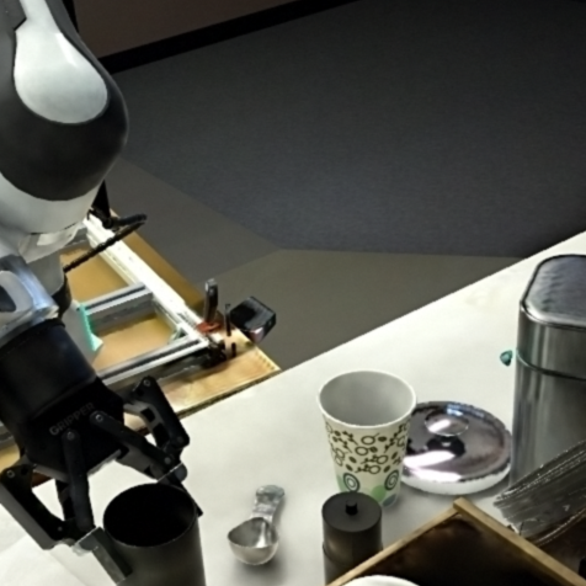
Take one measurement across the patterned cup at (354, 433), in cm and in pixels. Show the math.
True span ≈ 7.3 cm
Edges: (326, 428), (405, 444)
Span in pixels = √((405 - 326)² + (444 - 428)²) = 81 px
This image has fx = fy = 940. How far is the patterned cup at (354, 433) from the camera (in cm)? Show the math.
Distance from the camera = focal length × true span / span in pixels = 940 × 7.3 / 81 = 84.7 cm
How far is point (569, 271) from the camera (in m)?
0.807
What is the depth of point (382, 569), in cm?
58.0
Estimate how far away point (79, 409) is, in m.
0.657
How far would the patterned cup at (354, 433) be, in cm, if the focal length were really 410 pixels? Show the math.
Distance from the camera = focal length × true span / span in pixels = 410 × 7.3 / 81 = 37.0 cm
